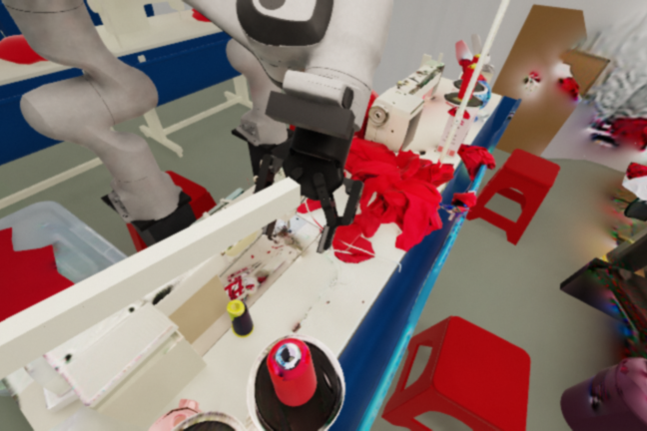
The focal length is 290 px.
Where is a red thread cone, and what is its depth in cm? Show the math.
Pixel: (297, 380)
Edge pixels: (271, 378), (313, 364)
Apparent span = √((313 - 271)² + (378 - 364)²) = 44 px
True span ≈ 4.5 cm
Depth = focal length × true span / apparent span = 290 × 4.5 / 44 = 29.7 cm
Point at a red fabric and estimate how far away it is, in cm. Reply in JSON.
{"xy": [423, 218], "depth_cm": 90.0}
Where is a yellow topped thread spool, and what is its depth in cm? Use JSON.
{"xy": [242, 329], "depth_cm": 62.5}
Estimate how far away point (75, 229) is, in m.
0.963
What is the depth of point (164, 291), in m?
0.504
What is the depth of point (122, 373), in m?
0.415
